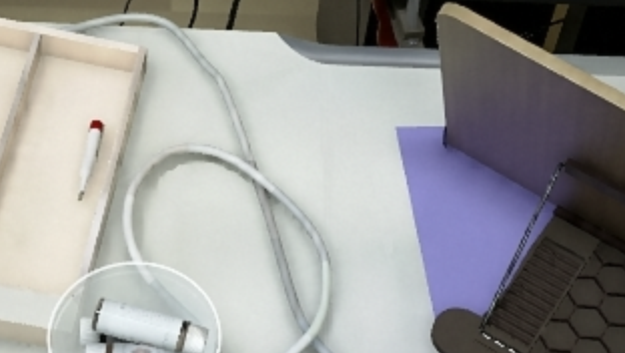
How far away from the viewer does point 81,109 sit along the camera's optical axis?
1.29 m

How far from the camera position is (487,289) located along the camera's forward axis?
1.23 meters

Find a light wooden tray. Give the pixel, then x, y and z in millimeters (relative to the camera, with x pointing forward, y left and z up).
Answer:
[15, 217], at (1221, 226, -31)

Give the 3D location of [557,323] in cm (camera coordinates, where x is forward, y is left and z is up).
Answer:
(121.2, -18.7, -11.2)

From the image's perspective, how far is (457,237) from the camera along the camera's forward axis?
4.131 feet

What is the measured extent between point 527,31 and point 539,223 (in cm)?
69.5

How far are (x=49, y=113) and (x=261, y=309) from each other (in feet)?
0.81

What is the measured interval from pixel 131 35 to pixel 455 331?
389 millimetres

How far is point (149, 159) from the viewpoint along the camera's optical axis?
1243 mm

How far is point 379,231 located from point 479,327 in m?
0.12

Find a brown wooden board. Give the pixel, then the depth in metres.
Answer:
[591, 283], 1.239 metres

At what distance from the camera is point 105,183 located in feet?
4.01

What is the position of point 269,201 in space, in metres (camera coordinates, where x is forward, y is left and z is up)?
(1.263, 0.034, -0.020)

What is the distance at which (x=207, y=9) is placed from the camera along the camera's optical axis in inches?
93.80

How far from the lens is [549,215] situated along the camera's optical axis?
128.3 centimetres

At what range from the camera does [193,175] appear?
1271mm
